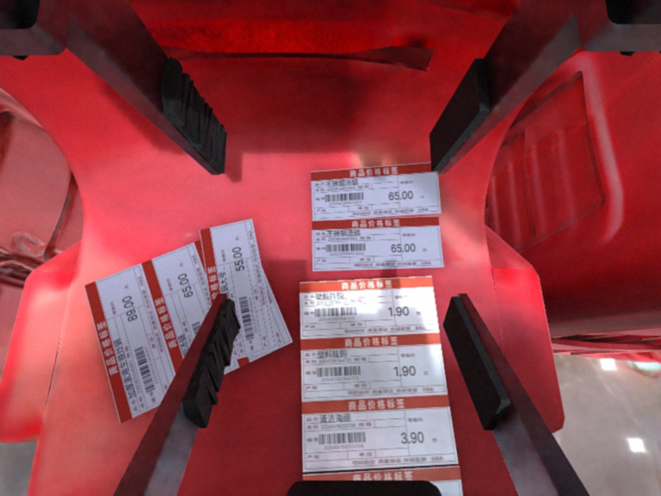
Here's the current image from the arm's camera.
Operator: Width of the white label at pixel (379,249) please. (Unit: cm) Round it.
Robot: 4 cm
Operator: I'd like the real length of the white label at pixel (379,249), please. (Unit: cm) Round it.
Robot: 9 cm
